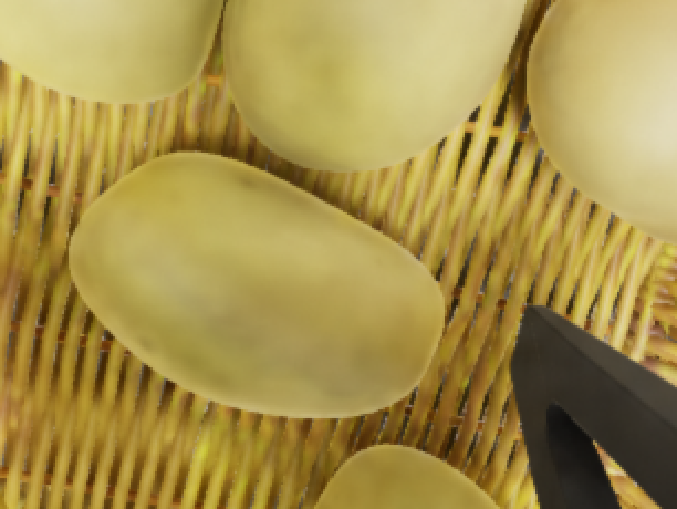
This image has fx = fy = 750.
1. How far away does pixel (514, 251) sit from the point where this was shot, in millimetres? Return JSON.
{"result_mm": 172}
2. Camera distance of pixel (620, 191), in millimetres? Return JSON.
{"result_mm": 126}
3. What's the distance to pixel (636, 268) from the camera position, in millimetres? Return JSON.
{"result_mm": 175}
